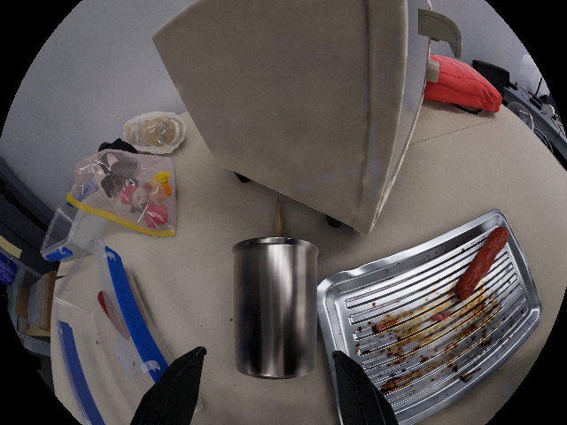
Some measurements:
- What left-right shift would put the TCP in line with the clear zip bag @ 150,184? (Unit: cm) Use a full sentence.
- With respect to the gripper tips, the lateral displacement of the clear zip bag @ 150,184 is 15.8 cm left.
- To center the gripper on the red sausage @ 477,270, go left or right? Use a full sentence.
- Compared with the jaws, the red sausage @ 477,270 is off to the right.
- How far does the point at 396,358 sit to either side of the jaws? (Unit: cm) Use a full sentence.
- To be in line with the point at 396,358, the fingertips should slide 8.5 cm right.
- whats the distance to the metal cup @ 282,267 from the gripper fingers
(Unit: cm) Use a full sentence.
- From the fingertips, the distance to the metal cup @ 282,267 comes to 4.6 cm.
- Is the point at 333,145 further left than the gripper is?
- no
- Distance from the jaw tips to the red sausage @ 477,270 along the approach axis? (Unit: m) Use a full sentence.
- The gripper's remaining advance to be level with the red sausage @ 477,270 is 0.022 m.
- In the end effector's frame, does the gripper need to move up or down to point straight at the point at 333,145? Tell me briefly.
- You'd move up.
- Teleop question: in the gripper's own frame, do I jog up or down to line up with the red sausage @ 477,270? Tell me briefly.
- Shift up.
